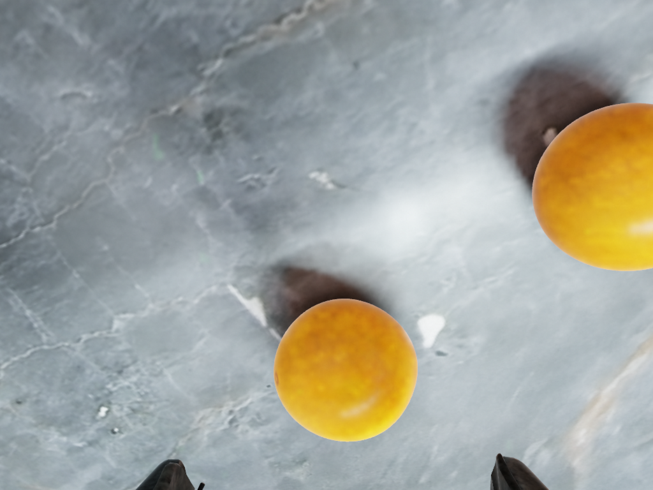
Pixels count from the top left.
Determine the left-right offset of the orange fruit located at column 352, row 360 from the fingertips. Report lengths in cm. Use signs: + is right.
+0.3
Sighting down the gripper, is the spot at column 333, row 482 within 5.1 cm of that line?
No.
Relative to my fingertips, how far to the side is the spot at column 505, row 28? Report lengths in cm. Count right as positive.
+3.2
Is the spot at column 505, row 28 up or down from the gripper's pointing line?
up
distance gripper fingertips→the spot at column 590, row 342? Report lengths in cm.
8.6
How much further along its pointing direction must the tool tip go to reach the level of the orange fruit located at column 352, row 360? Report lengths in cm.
2.5
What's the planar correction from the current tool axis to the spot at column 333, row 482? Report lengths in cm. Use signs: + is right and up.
[-0.1, -6.5]
